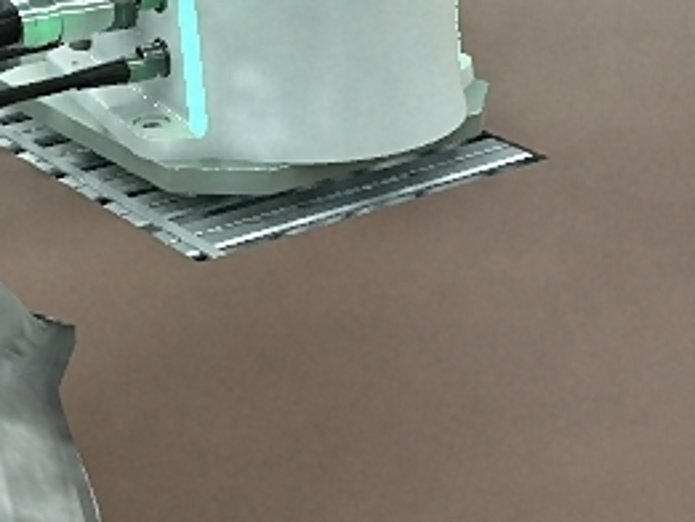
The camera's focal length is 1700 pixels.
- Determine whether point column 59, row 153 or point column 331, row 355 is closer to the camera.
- point column 331, row 355
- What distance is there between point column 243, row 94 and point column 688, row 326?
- 217 mm
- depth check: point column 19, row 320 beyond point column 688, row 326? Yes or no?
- no
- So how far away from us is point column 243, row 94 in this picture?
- 725 mm
